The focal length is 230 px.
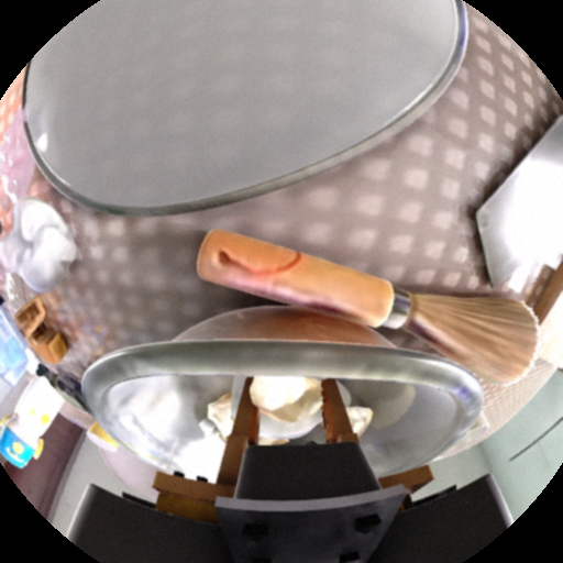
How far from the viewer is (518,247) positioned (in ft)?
0.350

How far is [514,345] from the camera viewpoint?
3.79 inches

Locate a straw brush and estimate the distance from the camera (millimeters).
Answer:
[462, 331], 104 millimeters

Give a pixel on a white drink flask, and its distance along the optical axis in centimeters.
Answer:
(50, 396), 22.7 centimeters

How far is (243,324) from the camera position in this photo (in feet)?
0.311

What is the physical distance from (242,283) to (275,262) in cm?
1.7

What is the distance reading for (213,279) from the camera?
10.4cm

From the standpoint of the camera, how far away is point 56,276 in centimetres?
11.1

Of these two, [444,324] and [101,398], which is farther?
[444,324]

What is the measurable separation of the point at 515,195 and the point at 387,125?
110 millimetres

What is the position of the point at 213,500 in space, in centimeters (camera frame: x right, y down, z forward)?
(-1.9, 6.3, 4.3)

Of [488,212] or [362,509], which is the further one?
[488,212]

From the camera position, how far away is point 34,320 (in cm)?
15.1

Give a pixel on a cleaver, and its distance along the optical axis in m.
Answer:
[498,221], 0.100 m

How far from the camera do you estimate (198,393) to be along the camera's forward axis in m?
0.189

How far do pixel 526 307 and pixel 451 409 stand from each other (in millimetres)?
121

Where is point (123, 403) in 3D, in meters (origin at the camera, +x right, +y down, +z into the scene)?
(-0.099, 0.076, 0.107)

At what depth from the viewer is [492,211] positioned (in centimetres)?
9.8

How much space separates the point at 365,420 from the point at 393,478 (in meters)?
0.132

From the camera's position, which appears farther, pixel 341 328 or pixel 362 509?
pixel 341 328
